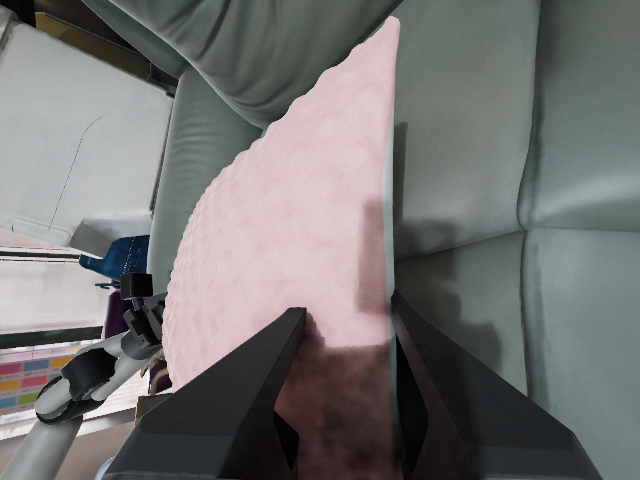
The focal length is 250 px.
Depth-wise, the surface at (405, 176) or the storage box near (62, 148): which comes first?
The surface at (405, 176)
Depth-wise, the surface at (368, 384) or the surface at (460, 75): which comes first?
The surface at (368, 384)
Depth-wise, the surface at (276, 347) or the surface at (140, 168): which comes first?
The surface at (276, 347)
